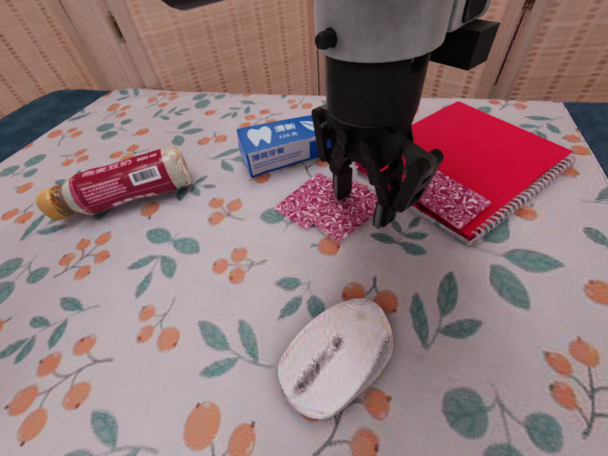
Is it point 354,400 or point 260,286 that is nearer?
point 354,400

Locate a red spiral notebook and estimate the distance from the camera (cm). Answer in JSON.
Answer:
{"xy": [466, 133], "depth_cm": 39.3}

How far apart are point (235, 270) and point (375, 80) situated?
0.217 meters

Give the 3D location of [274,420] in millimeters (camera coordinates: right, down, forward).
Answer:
(-22, 142, 209)

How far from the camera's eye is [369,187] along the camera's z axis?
36.6 cm

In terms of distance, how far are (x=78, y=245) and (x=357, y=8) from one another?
0.384 m

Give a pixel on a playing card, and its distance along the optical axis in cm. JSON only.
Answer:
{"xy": [325, 214], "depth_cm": 33.4}

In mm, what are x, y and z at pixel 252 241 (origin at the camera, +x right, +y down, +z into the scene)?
(-60, 15, 322)

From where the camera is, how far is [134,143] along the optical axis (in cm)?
49.1

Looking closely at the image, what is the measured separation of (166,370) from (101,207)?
9.35 inches

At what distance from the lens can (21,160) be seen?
0.489 metres

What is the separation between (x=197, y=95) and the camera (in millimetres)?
598

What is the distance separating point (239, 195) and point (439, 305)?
0.872 ft

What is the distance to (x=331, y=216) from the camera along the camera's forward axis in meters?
0.332

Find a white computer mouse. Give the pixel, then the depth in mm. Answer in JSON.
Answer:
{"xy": [345, 369], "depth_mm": 202}

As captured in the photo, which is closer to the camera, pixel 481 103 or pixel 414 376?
pixel 414 376

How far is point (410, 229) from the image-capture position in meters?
0.316

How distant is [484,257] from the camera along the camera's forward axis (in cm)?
28.5

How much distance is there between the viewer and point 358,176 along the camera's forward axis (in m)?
0.382

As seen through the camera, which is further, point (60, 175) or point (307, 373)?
point (60, 175)
